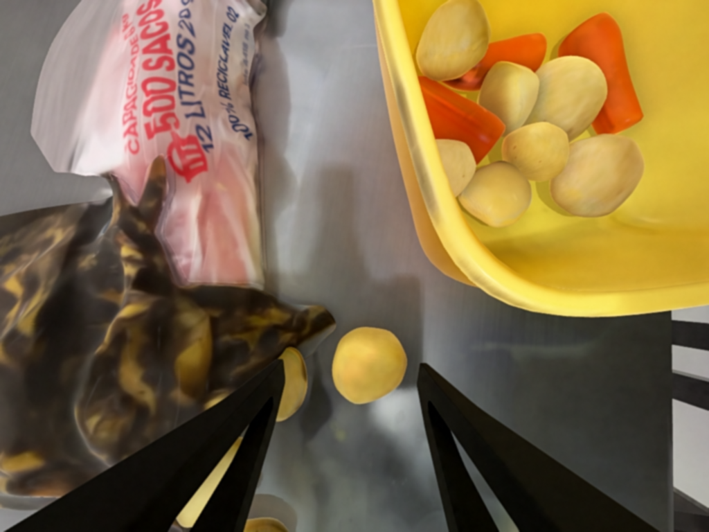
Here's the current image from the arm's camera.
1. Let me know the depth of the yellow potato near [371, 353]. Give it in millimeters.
about 118 mm
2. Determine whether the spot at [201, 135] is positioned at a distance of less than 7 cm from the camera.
no
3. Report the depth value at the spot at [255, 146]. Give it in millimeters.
about 154 mm
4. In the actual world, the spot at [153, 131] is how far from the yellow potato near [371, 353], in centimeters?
about 17.4 cm
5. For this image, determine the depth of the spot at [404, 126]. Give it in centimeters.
about 7.0 cm
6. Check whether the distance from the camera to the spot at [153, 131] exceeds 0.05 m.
yes
